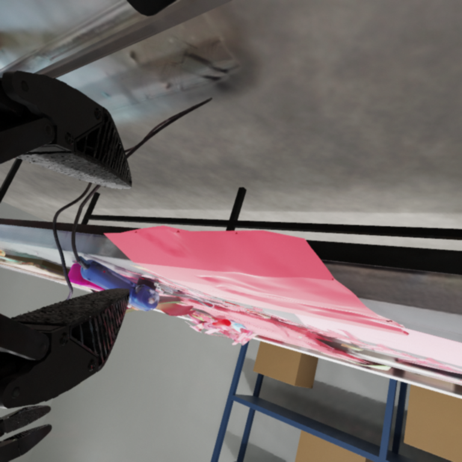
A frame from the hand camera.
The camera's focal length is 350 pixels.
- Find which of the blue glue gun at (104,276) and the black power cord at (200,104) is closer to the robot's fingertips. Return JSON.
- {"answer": "blue glue gun"}
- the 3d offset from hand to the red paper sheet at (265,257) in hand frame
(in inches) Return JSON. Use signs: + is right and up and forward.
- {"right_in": 3.1, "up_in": -0.4, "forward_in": 0.9}
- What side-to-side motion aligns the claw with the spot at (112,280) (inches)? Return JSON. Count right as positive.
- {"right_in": -5.2}
